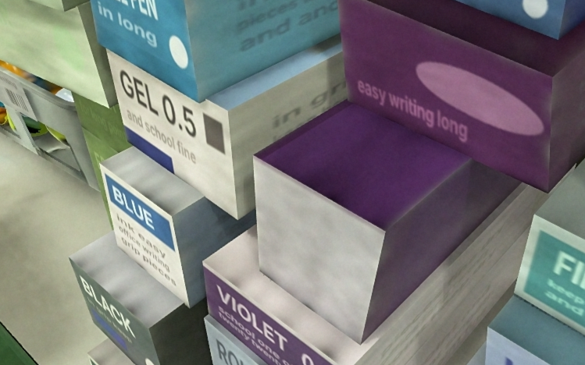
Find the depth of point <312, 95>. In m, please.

Approximately 0.160 meters

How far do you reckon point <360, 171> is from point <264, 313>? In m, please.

Approximately 0.050 meters

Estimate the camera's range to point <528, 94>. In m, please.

Approximately 0.116 meters

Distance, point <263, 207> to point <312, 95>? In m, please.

Approximately 0.037 meters

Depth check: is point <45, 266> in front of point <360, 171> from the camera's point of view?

No

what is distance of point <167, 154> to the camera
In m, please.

Approximately 0.171 meters

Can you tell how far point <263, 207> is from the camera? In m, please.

Approximately 0.143 meters

